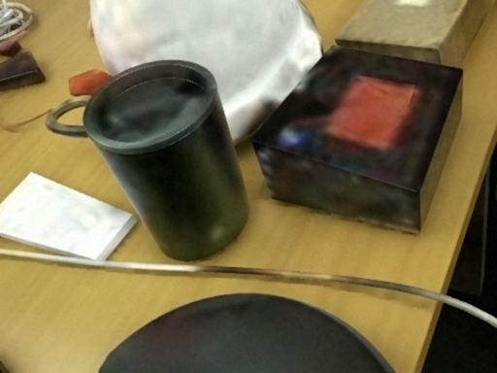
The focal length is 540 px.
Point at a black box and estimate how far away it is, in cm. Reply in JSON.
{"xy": [325, 152], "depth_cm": 34.8}
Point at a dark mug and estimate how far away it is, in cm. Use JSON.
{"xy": [187, 155], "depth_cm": 30.5}
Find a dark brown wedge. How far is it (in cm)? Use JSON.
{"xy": [19, 64], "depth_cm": 63.4}
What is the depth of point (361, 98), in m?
0.374
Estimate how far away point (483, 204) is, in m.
0.962
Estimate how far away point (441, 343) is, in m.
1.062
